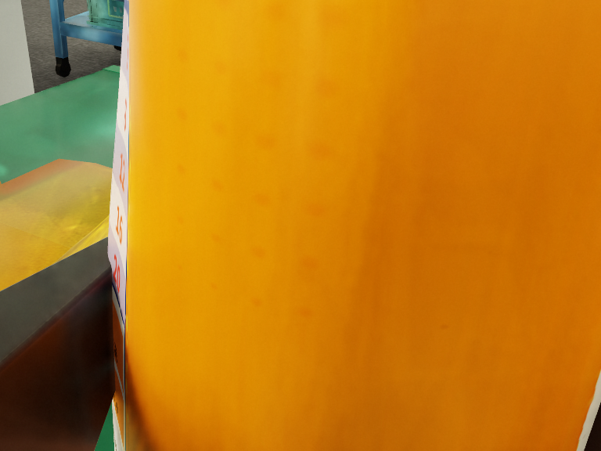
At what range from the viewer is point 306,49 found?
48 mm

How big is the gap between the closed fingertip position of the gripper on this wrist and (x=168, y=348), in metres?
0.047

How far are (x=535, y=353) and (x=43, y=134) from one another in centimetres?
61.1

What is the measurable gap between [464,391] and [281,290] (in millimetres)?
20

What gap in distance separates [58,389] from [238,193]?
3.8cm

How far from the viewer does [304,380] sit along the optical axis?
6.0cm

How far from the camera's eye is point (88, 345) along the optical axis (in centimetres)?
8.5

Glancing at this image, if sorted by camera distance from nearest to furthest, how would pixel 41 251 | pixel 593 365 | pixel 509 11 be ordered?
pixel 509 11, pixel 593 365, pixel 41 251

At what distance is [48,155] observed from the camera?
22.61 inches

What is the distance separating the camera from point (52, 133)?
0.616 m

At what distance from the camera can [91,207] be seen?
0.497 meters

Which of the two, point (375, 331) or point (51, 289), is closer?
point (375, 331)

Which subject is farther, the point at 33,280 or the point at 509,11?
the point at 33,280

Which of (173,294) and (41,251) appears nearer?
(173,294)

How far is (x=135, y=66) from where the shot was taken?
0.061m

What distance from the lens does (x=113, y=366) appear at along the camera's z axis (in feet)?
0.316

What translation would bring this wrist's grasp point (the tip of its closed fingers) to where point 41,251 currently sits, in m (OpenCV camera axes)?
(-0.168, 0.008, 0.329)

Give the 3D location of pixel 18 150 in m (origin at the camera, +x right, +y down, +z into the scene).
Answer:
(-0.235, -0.062, 0.579)

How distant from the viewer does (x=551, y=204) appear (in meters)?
0.056

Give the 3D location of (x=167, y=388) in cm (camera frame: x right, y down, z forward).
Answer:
(-1.3, 1.6, 6.9)

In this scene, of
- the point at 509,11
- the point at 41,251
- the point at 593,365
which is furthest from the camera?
the point at 41,251

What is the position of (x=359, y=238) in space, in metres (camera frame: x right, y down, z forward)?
(0.004, 0.001, 0.053)

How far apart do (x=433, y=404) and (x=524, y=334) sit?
10 millimetres

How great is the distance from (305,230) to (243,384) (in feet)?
0.056

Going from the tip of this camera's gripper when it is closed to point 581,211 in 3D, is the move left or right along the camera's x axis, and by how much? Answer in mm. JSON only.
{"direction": "right", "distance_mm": 19}

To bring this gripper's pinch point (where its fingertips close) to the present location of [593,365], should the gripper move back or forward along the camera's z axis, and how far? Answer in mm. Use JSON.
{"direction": "back", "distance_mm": 43}
